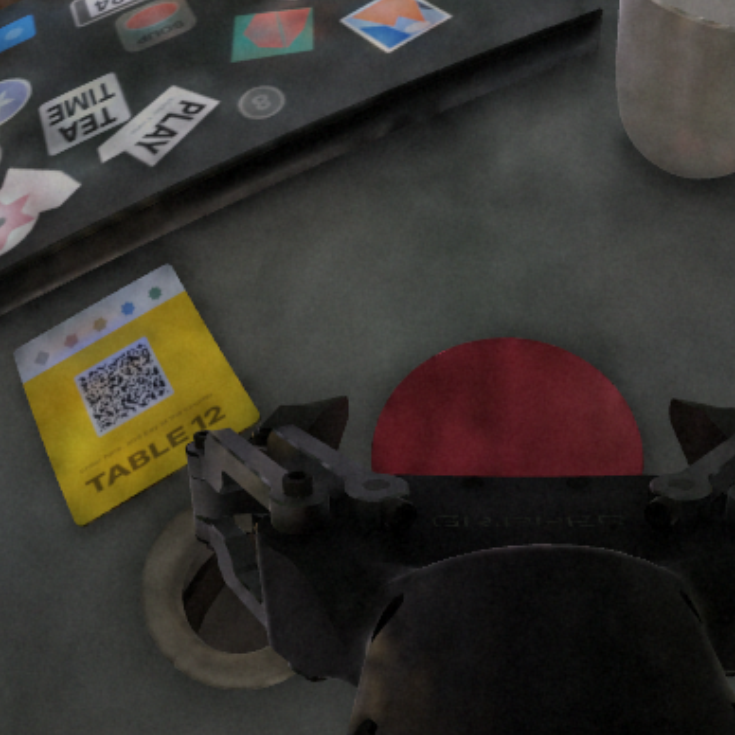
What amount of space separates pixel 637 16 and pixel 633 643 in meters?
0.244

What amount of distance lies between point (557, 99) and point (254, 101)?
151 millimetres

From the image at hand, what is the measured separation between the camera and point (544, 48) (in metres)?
0.339

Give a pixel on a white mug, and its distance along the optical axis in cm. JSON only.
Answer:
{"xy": [732, 76], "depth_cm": 23.0}

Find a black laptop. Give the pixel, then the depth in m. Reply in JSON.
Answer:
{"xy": [336, 29], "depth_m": 0.346}

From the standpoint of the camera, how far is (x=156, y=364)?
0.284m

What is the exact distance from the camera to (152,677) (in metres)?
0.224

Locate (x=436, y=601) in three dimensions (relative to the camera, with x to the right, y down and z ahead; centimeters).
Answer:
(0.8, 2.9, 8.7)

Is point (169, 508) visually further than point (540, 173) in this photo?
No

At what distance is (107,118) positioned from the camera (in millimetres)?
332

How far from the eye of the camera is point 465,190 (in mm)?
315

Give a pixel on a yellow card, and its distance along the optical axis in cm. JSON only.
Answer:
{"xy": [160, 374], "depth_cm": 28.1}

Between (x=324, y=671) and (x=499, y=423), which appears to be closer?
(x=324, y=671)

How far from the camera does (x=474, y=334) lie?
0.276 metres

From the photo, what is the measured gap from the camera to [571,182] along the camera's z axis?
310 millimetres

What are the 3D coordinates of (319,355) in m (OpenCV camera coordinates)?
(-0.018, -0.004, 0.280)

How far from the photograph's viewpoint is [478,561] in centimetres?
9.1

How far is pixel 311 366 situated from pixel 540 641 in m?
0.212

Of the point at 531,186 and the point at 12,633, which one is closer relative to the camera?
the point at 12,633

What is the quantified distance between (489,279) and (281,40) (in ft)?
0.558
